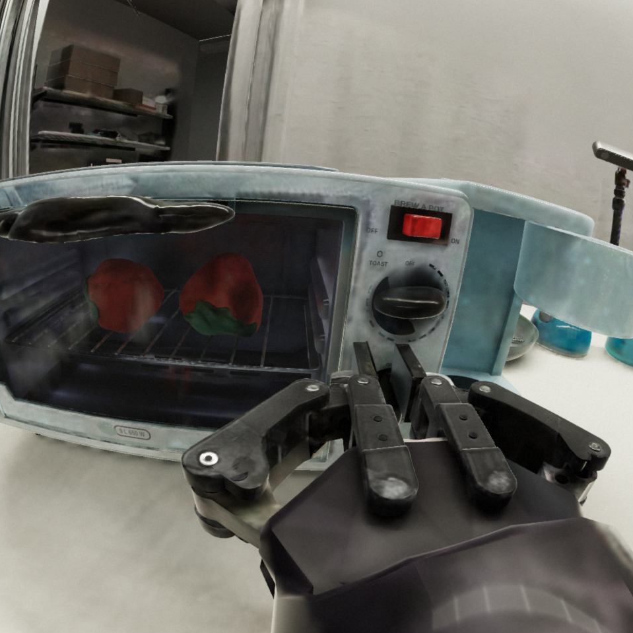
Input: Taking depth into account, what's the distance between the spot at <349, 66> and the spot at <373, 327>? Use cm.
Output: 107.0
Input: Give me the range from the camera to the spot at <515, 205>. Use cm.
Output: 15.3
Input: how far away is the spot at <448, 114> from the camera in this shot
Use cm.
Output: 87.0
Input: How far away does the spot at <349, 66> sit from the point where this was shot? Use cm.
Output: 89.7
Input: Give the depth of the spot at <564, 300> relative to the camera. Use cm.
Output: 18.3
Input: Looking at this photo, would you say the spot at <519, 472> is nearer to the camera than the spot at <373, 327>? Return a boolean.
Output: True
